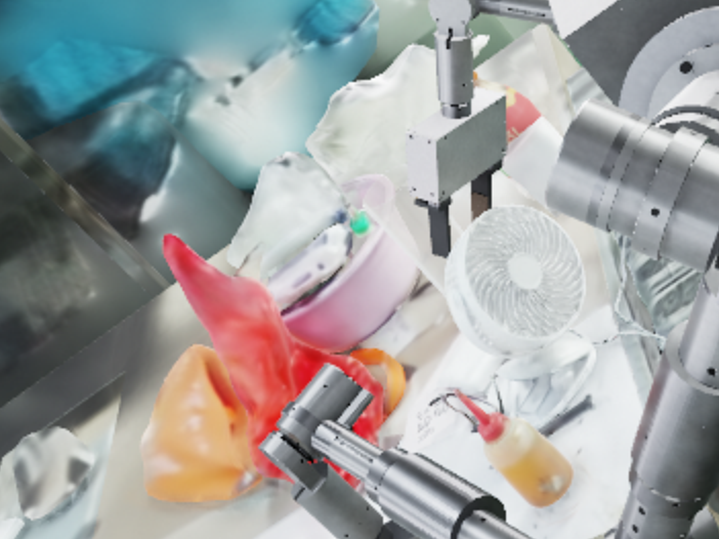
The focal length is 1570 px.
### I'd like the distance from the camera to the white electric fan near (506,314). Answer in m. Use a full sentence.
Seen from the camera, the white electric fan near (506,314) lies at a depth of 1.76 m.

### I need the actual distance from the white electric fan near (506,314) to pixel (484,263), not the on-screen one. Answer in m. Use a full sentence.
The distance of the white electric fan near (506,314) from pixel (484,263) is about 0.06 m.

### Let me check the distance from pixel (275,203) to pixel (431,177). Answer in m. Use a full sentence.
The actual distance between pixel (275,203) and pixel (431,177) is close to 0.48 m.

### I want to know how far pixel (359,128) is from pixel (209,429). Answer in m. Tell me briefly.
distance from pixel (359,128) to pixel (209,429) is roughly 0.58 m

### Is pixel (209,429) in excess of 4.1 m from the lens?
nope

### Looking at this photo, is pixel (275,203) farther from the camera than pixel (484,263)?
yep

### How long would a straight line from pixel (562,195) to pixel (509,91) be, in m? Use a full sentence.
The real-world distance between pixel (562,195) and pixel (509,91) is approximately 1.19 m.

